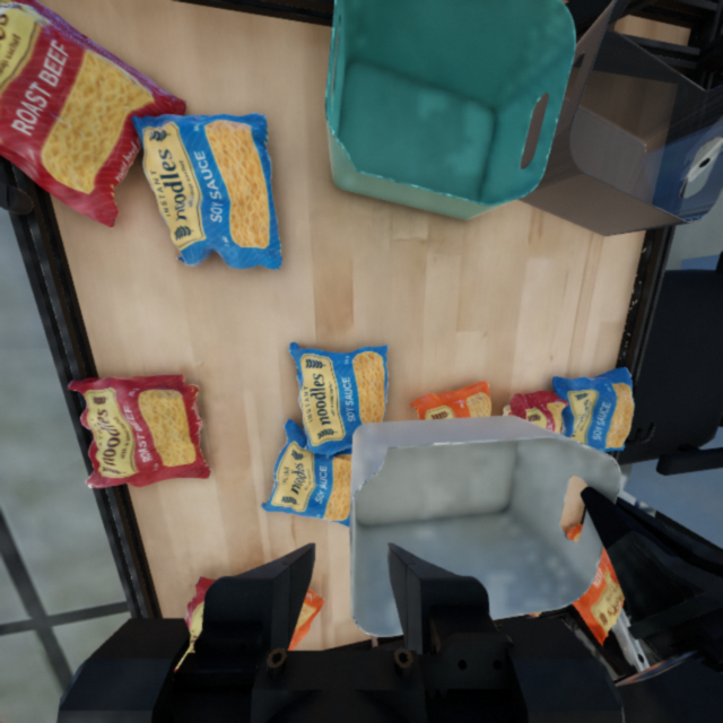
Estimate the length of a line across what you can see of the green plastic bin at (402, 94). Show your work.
Actual span ≈ 20.6 cm
Edges: (325, 110), (560, 110)
Span in pixels = 560 - 325 = 235 px
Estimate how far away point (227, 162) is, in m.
0.21
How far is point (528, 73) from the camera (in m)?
0.23
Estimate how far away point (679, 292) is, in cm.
60.4
